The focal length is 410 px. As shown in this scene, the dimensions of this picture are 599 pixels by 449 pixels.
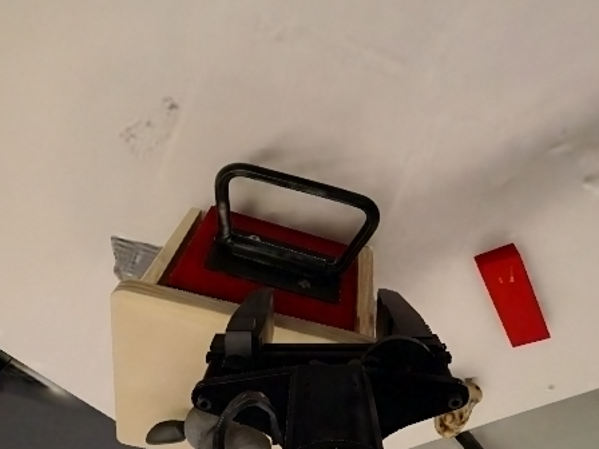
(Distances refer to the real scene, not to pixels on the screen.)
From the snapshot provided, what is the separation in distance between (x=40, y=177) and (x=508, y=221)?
0.34m

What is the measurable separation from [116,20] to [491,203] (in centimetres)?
26.3

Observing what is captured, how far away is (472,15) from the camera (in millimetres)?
222

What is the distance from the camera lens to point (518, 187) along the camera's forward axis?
270mm

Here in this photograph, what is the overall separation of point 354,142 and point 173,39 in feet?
0.41

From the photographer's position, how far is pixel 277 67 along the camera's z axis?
0.25 m

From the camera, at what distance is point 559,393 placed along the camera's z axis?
370 mm

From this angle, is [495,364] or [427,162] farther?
[495,364]

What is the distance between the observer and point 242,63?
0.25 m

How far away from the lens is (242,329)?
16.4cm

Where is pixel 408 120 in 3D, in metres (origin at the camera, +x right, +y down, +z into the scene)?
(0.068, -0.065, 0.256)

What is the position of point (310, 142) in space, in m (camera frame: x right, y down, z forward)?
(0.008, -0.054, 0.271)

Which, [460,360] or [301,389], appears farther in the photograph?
[460,360]

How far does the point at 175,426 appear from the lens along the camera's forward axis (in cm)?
25.2

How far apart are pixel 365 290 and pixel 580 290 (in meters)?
0.18

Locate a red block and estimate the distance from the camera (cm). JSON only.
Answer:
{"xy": [515, 295], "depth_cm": 29.9}

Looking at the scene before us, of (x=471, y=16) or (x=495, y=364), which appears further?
(x=495, y=364)

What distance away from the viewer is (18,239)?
0.34m
